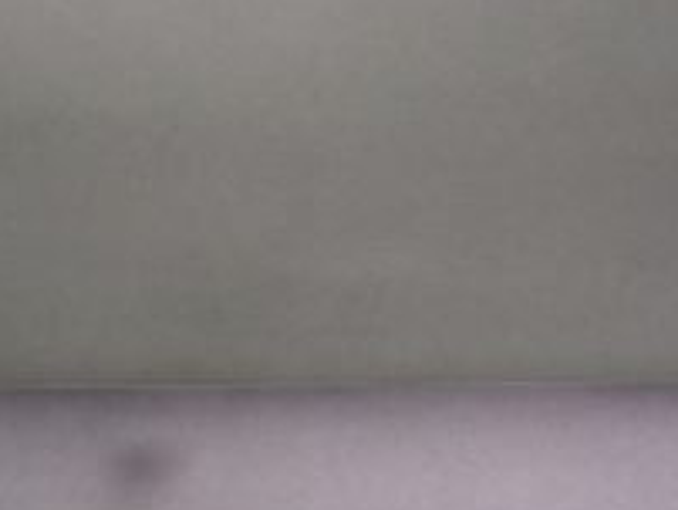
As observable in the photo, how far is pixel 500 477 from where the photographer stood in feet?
0.653

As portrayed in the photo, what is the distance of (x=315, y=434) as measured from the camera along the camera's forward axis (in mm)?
199

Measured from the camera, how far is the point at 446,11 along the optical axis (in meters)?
0.124

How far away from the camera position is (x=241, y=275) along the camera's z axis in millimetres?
167

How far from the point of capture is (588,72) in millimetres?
134

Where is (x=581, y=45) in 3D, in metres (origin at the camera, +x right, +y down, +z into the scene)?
(0.022, -0.019, 0.130)

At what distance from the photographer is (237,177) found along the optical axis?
0.147 meters

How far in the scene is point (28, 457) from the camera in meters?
0.192

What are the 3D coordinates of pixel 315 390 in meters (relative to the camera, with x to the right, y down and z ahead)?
(-0.003, 0.019, 0.202)

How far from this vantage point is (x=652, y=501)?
20.0 centimetres

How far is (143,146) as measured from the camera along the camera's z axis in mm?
141
